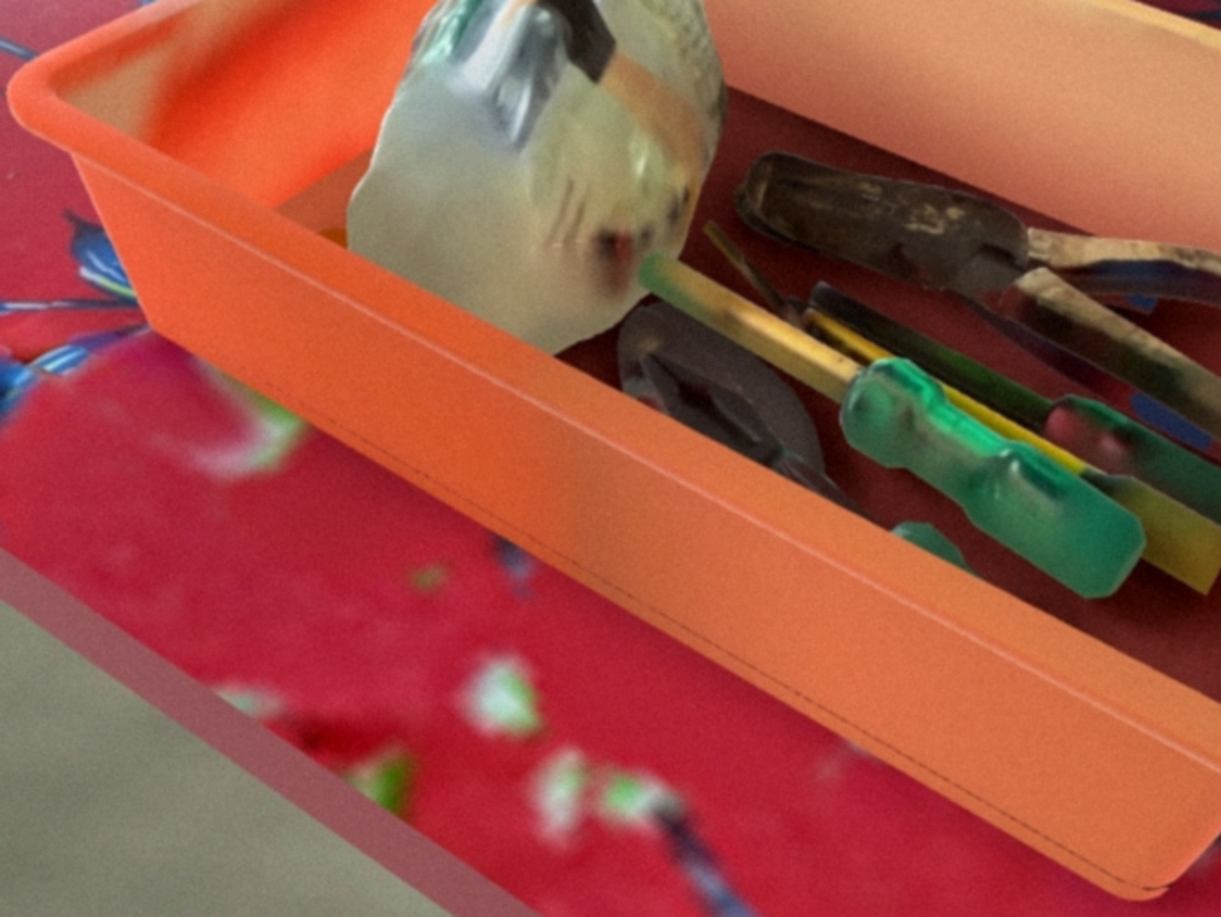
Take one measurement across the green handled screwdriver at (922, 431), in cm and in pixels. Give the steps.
Actual size ≈ 13.0 cm
Endpoints: (654, 253), (1131, 570)
Apparent size = √((1131 − 654)² + (570 − 253)²) = 573 px
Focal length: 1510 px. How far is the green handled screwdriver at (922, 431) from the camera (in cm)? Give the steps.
Depth = focal length × actual size ÷ apparent size = 1510 × 13.0 ÷ 573 = 34.3 cm
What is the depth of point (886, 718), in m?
0.273
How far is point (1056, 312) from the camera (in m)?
0.350
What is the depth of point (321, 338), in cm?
30.9
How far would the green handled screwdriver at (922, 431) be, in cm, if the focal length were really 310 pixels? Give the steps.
Depth = focal length × actual size ÷ apparent size = 310 × 13.0 ÷ 573 = 7.0 cm
